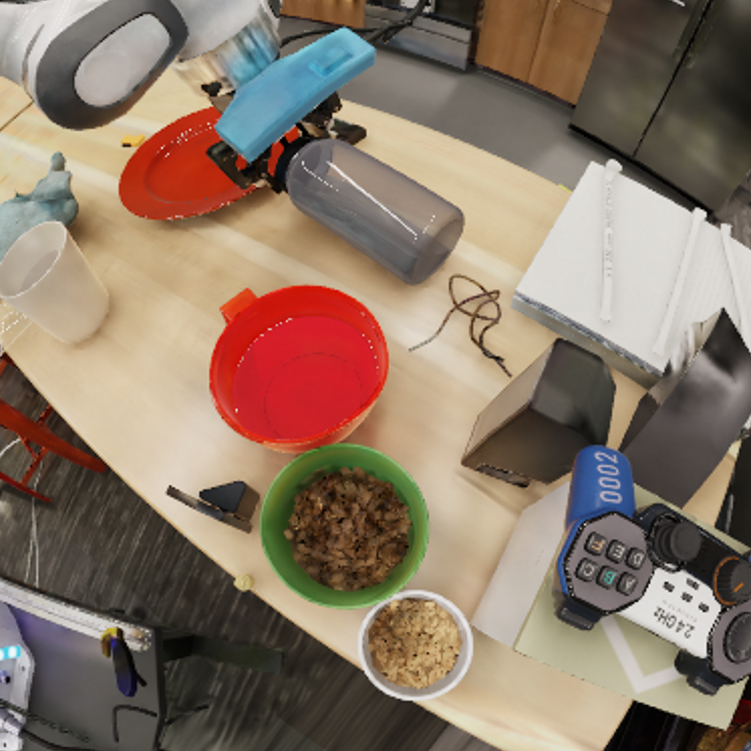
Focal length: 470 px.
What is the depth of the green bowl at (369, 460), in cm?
34.4
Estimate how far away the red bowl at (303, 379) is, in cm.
37.3
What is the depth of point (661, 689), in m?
0.207
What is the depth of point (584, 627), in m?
0.195
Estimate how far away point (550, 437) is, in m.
0.276
